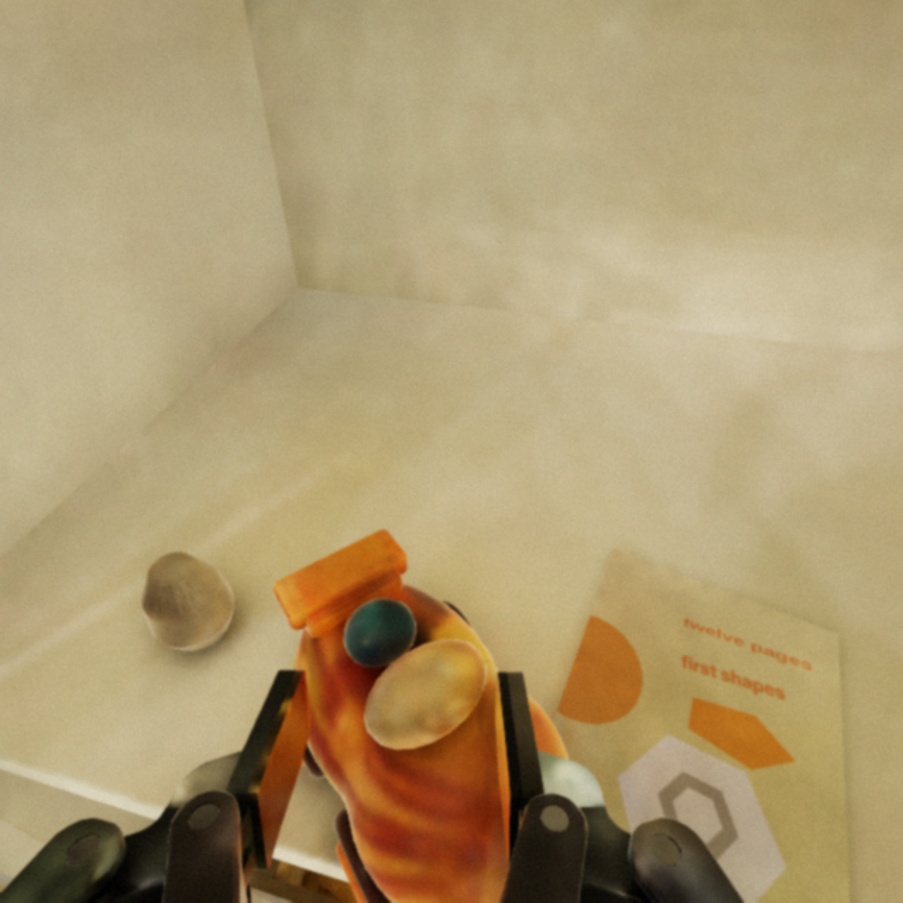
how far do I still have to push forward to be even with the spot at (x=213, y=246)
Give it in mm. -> 288
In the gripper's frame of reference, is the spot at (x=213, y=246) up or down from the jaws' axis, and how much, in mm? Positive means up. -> 132
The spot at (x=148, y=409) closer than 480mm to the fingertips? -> yes
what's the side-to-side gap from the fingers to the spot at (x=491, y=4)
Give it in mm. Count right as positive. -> 39
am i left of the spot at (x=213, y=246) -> no
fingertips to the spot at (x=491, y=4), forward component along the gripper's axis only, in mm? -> 290
